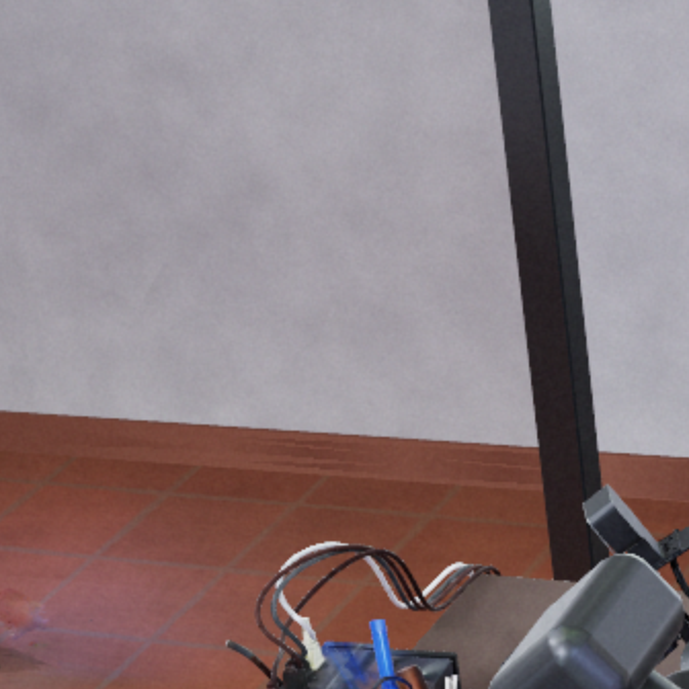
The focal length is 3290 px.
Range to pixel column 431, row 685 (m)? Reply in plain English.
Around 3.39 meters.
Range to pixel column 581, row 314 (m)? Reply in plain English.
Around 4.21 meters.
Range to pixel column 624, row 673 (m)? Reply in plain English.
Around 2.30 meters.
